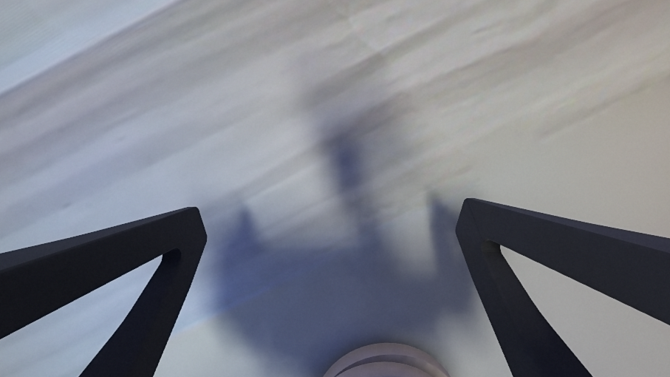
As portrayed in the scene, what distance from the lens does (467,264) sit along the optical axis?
79mm

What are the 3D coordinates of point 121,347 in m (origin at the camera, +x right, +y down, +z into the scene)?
(-0.052, 0.039, 0.058)

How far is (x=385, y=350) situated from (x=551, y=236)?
0.337ft

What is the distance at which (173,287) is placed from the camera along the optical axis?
69 millimetres

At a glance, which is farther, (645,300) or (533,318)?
(533,318)

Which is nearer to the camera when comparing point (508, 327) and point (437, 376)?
point (508, 327)

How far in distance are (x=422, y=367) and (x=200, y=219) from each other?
0.407ft

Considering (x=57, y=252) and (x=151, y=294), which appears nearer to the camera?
(x=57, y=252)

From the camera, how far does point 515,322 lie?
60 millimetres

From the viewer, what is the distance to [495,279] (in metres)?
0.067

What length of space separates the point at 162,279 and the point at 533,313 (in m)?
0.100

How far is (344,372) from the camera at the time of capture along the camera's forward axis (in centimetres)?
11.7

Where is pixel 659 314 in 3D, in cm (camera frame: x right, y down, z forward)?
(4.5, 1.8, 3.5)

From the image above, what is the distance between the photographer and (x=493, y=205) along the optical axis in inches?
2.66

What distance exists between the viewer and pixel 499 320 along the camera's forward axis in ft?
0.214

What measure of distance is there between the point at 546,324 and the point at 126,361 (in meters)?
0.101

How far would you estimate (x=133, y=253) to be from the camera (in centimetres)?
5.6
